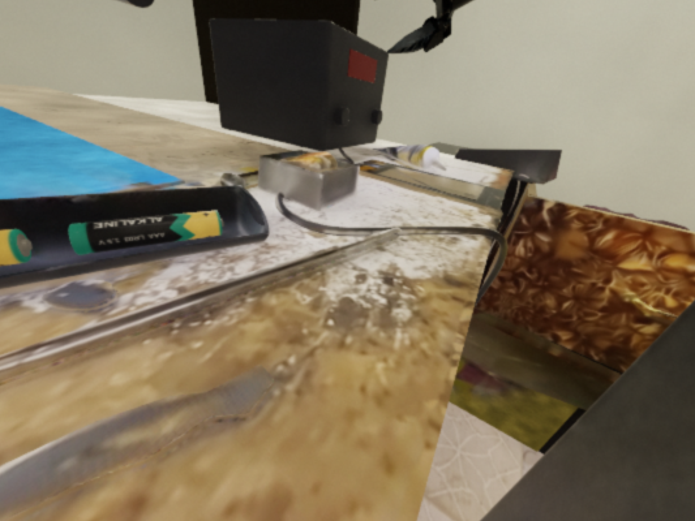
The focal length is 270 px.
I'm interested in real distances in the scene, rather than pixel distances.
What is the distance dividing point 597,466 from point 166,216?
0.239 metres

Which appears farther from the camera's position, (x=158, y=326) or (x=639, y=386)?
(x=639, y=386)

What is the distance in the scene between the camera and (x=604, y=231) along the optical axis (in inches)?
16.16

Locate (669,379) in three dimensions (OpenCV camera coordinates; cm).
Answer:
(14.5, 5.3, 11.9)

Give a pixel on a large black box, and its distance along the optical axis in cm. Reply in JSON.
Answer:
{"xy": [330, 73], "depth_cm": 29.0}

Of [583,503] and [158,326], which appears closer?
[158,326]

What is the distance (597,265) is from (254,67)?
0.603 metres

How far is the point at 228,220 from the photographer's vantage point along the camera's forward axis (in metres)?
0.121

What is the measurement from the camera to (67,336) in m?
0.065

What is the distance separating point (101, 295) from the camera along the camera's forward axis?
0.256 feet

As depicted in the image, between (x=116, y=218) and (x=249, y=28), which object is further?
(x=249, y=28)

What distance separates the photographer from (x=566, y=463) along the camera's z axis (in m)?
0.171

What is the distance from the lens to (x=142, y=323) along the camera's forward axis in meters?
0.071

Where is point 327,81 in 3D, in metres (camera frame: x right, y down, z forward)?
(-0.022, -0.207, 0.292)

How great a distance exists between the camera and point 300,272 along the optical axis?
0.323ft

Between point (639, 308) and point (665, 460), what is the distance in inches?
18.79

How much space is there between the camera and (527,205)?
1.477 ft

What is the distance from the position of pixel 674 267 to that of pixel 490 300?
26.5cm

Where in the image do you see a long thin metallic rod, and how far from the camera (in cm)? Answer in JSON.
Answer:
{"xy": [112, 334], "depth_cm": 6.7}

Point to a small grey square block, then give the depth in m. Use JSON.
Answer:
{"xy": [322, 188], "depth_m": 0.143}
